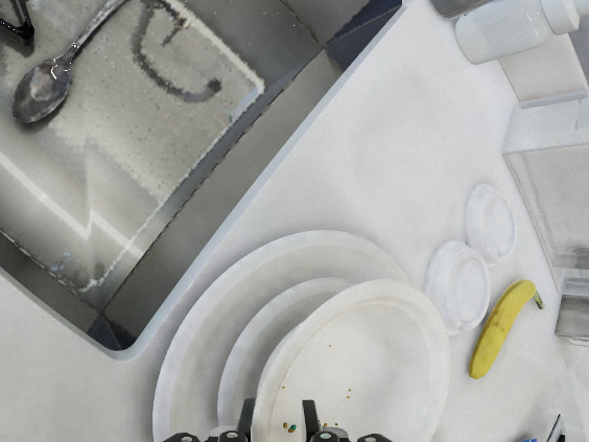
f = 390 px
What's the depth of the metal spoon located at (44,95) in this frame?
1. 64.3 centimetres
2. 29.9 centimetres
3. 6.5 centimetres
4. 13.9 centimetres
2
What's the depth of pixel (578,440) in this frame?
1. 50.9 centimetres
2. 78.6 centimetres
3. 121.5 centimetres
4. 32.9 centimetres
2
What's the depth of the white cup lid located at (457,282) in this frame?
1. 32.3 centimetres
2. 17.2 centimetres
1
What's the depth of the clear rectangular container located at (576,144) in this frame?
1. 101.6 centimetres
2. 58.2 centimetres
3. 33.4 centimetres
3
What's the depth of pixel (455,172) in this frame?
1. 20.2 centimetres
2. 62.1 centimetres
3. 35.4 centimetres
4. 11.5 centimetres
3
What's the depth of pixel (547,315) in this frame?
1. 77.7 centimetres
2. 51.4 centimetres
2
